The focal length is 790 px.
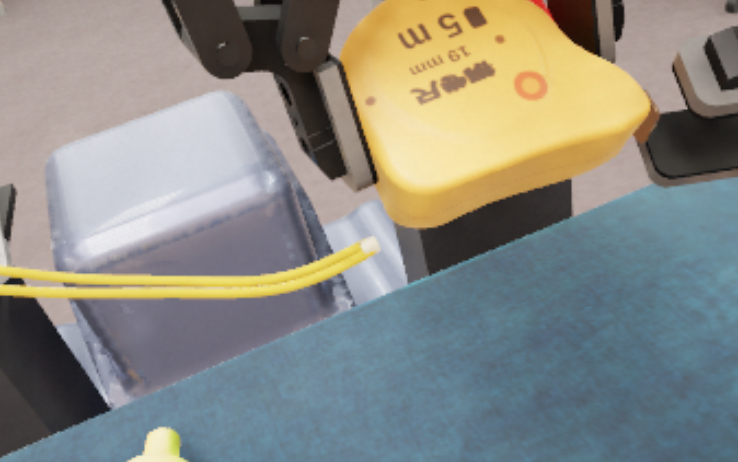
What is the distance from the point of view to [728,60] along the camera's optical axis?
0.20 meters

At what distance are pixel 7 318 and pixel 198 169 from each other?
0.21 meters

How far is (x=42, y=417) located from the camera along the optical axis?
2.273 feet

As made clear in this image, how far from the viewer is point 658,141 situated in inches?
9.34

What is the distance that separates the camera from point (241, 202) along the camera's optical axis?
0.67 meters

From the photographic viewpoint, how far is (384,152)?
20.8 cm

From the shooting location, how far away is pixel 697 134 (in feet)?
0.78

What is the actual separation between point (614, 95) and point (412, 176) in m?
0.06

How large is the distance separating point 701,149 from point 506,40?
6.9 cm

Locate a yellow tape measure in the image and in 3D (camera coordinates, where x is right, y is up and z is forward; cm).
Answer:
[498,112], at (3.4, 3.1, 21.0)

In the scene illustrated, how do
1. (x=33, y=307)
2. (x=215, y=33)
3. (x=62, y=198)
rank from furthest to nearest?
(x=33, y=307), (x=62, y=198), (x=215, y=33)

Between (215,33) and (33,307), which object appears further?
(33,307)

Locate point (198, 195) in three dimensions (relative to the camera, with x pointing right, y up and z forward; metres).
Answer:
(-0.140, 0.028, 0.664)

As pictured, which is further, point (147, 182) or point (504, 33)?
point (147, 182)

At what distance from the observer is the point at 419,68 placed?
217mm

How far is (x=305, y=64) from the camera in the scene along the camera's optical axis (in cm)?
19.2

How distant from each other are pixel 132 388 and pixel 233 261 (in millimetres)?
163

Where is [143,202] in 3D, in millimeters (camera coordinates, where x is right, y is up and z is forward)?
(-187, 22, 669)
